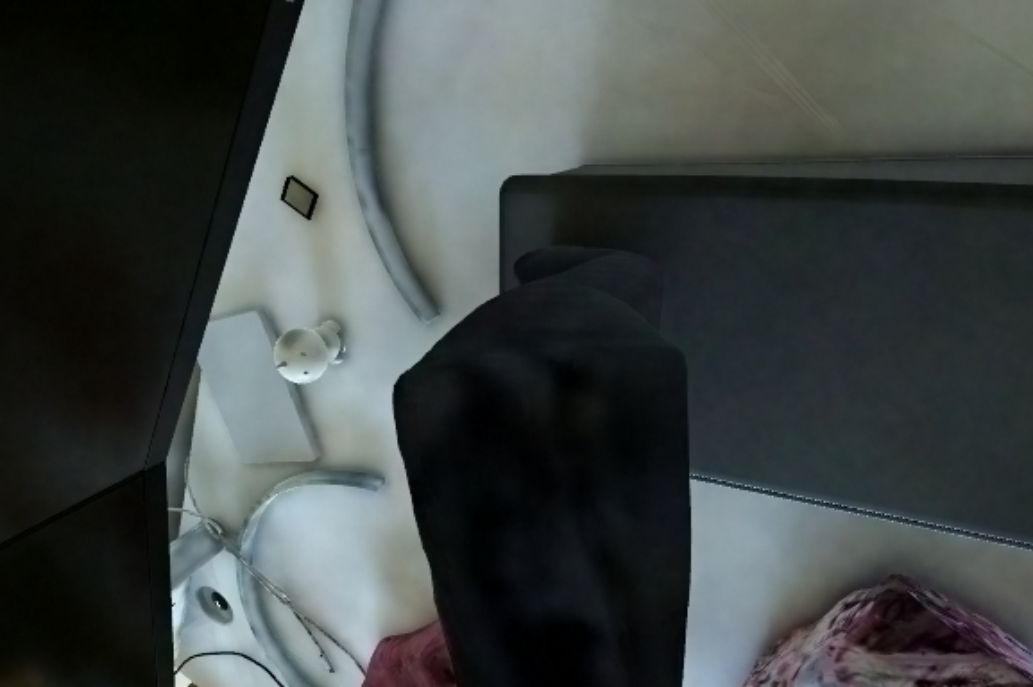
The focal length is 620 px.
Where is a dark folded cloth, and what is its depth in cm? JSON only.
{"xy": [584, 646], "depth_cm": 8.6}
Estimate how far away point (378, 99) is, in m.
0.45
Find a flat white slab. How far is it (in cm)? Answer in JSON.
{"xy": [242, 390], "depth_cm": 63.6}
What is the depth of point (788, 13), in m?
0.33
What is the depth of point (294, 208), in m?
0.52
